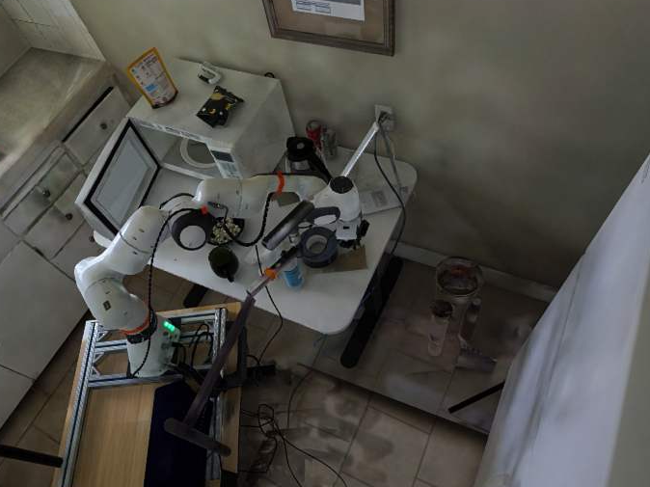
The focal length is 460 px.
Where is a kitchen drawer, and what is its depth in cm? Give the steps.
Position in the image: (64, 170)
Edge pixels: (10, 228), (72, 162)
Span in the image = √((72 - 10)² + (228 - 162)²) = 91 px
Real span ≈ 41.4 cm
Distance from the camera = focal length · real span / span in the image = 460 · 41.4 / 91 = 209.3 cm
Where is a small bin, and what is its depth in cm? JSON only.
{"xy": [446, 309], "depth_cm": 190.7}
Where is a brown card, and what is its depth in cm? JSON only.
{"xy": [339, 262], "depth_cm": 171.5}
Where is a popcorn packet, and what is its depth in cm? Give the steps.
Position in the image: (211, 110)
Edge pixels: (208, 124), (231, 92)
Span in the image = √((231 - 208)² + (124 - 92)²) = 39 px
Real span ≈ 14.8 cm
Distance from the camera = focal length · real span / span in the image = 460 · 14.8 / 39 = 174.6 cm
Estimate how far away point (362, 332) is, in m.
2.348
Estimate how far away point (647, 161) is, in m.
0.924
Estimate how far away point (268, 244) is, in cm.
121.9
